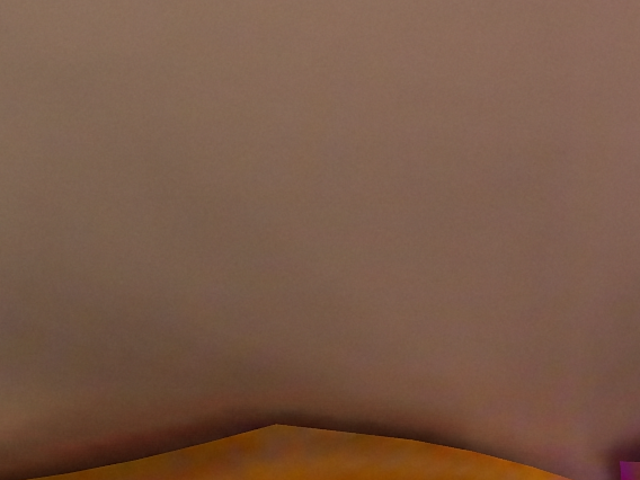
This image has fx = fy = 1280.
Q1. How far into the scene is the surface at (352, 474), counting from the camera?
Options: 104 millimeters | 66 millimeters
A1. 104 millimeters

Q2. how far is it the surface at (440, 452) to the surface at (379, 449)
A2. 5 millimeters

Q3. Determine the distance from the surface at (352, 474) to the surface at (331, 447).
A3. 3 millimeters

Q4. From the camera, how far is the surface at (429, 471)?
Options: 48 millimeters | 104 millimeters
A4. 104 millimeters

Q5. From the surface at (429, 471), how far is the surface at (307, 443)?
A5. 10 millimeters

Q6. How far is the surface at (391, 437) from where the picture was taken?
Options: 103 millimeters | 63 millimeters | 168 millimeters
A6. 103 millimeters

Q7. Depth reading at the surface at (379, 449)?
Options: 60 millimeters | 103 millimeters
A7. 103 millimeters

